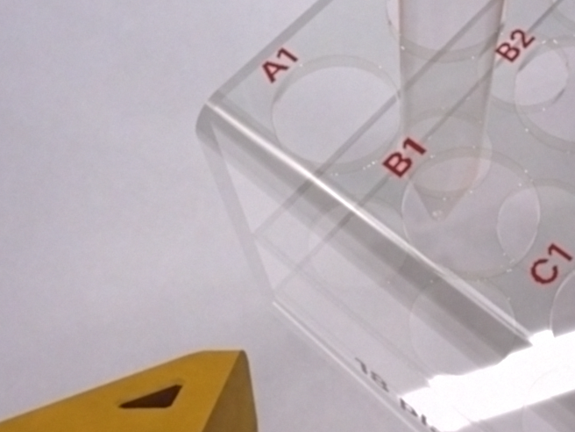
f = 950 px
In the actual world, the point at (129, 78) is how far from the point at (43, 55)? (in cm)
Answer:
Approx. 2.3 cm.
Does the point at (28, 119) lie farther from the camera than the point at (95, 407)? Write 1 for yes and 0 for no.
Answer:
1
I'd like the distance from the camera to the point at (44, 332). (in cm)
Answer:
Approx. 20.2 cm.
I'd like to know which is nearer the camera: the point at (129, 78) or the point at (391, 423).
Answer:
The point at (391, 423).
At what distance from the camera does the point at (43, 55) appear? (in cm)
Answer:
Approx. 23.5 cm.
Distance of the point at (329, 118) from the lens? (in cm)
Answer:
Approx. 21.6 cm.
Checking: how far is the point at (95, 407) from the point at (44, 332)? (in cm)
Answer:
Approx. 12.4 cm.
